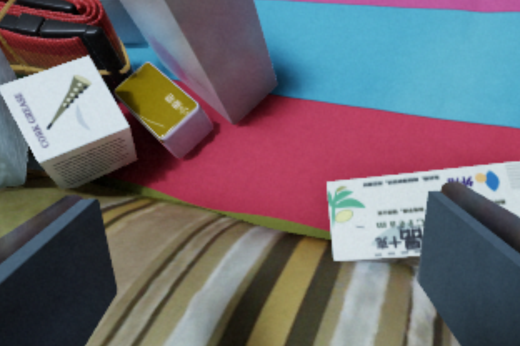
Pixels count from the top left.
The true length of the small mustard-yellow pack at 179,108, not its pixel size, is 0.050 m.
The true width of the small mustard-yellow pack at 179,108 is 0.026 m.
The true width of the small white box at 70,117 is 0.039 m.
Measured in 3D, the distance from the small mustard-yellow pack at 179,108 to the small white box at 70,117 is 0.047 m.
